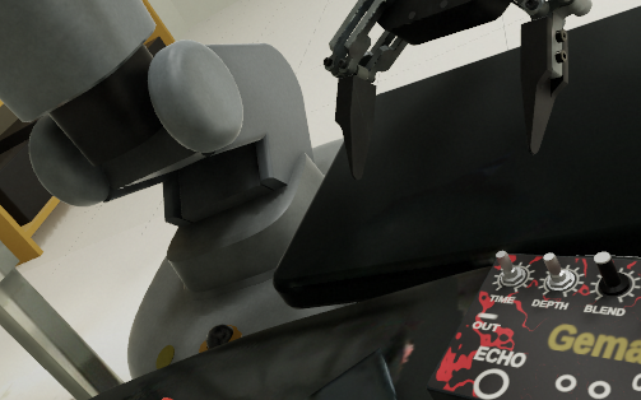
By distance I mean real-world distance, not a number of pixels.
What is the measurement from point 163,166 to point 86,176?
0.354 feet

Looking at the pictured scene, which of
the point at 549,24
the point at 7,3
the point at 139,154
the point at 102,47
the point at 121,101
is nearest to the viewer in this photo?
the point at 549,24

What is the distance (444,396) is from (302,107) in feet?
2.752

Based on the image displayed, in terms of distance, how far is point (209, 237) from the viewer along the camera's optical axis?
3.193ft

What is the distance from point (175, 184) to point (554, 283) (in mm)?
796

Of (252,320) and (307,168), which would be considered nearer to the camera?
(252,320)

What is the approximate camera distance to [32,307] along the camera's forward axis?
730 millimetres

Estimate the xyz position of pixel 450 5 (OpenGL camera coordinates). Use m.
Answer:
(0.065, 0.098, -0.335)

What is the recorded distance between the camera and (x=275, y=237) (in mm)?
923

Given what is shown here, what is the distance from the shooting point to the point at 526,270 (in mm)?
349

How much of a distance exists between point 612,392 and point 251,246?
0.689 metres

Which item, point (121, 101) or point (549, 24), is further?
point (121, 101)

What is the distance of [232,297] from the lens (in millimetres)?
956

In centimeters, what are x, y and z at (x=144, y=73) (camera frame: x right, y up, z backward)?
(-22.2, 16.0, -82.1)

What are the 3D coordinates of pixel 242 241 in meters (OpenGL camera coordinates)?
(-0.109, -0.058, -0.925)

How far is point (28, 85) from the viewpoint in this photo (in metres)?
0.741

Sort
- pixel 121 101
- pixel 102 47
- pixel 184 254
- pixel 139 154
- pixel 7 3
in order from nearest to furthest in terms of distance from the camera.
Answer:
pixel 7 3 → pixel 102 47 → pixel 121 101 → pixel 139 154 → pixel 184 254

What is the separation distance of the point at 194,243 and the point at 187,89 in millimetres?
298

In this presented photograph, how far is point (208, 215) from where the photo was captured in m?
1.034

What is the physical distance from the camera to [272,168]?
0.948 m

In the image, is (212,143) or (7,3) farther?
(212,143)

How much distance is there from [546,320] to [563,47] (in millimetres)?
127

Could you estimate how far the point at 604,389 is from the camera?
27.5 centimetres
